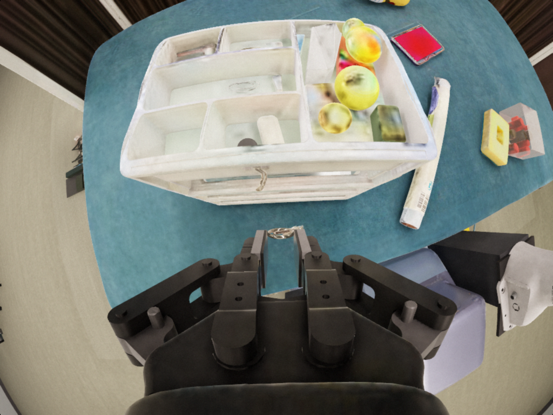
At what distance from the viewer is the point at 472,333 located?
0.32 m

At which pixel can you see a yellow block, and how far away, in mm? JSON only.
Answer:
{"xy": [492, 133], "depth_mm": 332}

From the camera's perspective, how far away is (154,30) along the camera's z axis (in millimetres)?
406

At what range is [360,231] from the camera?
1.207 ft

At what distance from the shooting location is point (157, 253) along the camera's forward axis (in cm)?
38.0

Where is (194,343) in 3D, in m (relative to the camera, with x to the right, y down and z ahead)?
(-0.025, 0.041, 0.060)

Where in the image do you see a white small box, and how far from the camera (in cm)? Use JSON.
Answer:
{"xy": [325, 59], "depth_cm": 16.2}

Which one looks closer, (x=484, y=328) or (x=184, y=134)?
(x=184, y=134)

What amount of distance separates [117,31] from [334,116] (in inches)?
38.54

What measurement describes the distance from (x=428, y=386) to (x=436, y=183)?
1.349 feet

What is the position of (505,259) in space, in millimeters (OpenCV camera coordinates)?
(503, 113, 342)

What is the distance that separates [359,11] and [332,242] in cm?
50.9

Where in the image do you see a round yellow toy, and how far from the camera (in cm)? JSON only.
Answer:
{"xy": [363, 95], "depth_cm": 14.2}

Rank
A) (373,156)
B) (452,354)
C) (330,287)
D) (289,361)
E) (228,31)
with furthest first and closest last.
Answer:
(452,354), (228,31), (373,156), (330,287), (289,361)

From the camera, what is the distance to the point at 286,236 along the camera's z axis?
0.485ft

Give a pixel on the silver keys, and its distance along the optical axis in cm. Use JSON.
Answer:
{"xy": [286, 233], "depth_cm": 16.1}

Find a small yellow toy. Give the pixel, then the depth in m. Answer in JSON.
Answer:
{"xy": [337, 112], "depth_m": 0.147}

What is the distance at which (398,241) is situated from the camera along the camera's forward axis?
0.36 metres

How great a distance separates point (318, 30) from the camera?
0.541ft

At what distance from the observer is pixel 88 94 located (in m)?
0.41

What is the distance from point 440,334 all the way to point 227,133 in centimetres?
19.7

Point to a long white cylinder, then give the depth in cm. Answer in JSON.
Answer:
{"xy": [427, 172], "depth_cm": 33.0}

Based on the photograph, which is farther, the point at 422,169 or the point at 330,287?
the point at 422,169
